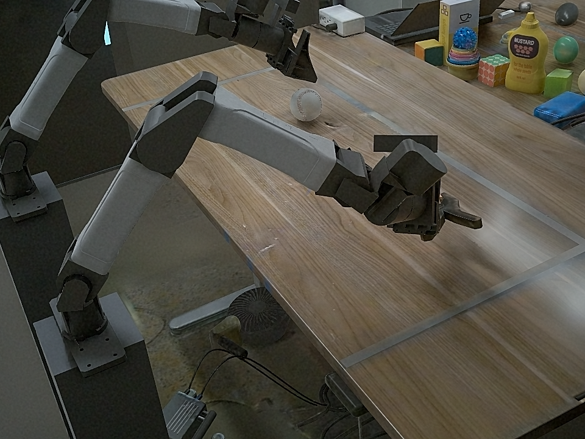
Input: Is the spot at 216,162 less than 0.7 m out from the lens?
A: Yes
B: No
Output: B
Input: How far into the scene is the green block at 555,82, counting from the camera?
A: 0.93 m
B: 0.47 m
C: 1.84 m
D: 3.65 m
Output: C
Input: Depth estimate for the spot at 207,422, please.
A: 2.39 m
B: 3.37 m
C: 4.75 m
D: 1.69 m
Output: D
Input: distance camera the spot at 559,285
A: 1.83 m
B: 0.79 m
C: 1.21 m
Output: C
